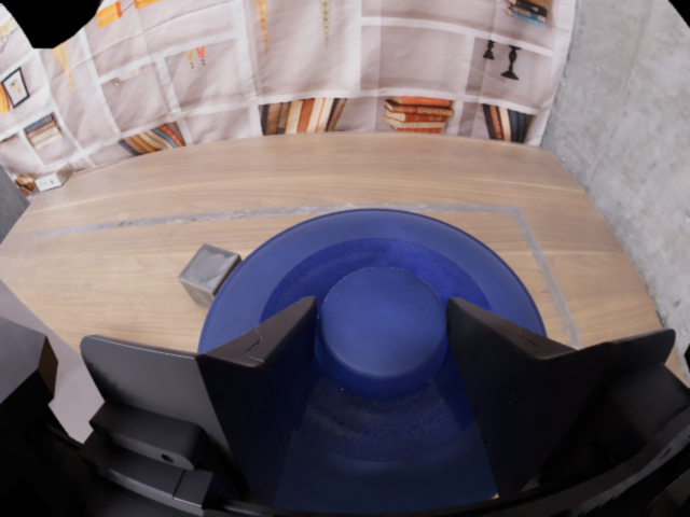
[request] Work out how far the point at column 318, row 447 is from the camera's viewpoint.
[reply] About 0.082 m.
[request] Work out how far the point at column 427, row 329 is from the camera's viewpoint.
[reply] About 0.095 m.
[request] Work out how far the point at column 281, row 485 is from the camera's viewpoint.
[reply] About 0.076 m.
[request] Work out how far the point at column 409, row 467 is from the camera's viewpoint.
[reply] About 0.077 m.
